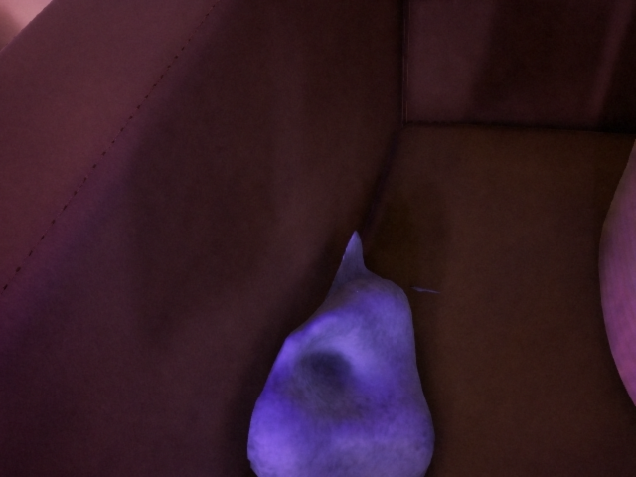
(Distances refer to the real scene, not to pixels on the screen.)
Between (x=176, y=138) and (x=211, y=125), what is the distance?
0.89 inches

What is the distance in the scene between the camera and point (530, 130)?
0.493 m

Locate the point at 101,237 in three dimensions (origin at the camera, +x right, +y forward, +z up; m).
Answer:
(-0.066, 0.166, 0.000)

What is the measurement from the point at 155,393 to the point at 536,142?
1.312 feet

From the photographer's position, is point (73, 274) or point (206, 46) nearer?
point (73, 274)

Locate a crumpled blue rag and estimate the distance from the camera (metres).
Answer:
(330, 409), 0.291 metres

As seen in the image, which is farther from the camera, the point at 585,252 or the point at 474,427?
the point at 585,252

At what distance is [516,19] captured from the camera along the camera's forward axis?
450mm

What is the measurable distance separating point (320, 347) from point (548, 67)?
1.071 ft

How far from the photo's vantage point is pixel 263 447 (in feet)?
0.852

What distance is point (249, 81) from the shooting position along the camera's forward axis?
0.237m

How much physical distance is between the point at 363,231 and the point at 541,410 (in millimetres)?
209

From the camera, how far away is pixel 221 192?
0.743ft

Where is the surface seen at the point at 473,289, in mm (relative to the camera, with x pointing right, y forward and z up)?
(112, 392, -37)

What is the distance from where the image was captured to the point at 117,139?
6.87 inches

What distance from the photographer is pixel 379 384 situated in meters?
0.314

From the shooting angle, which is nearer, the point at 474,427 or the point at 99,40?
the point at 99,40

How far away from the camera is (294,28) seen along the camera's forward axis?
273mm
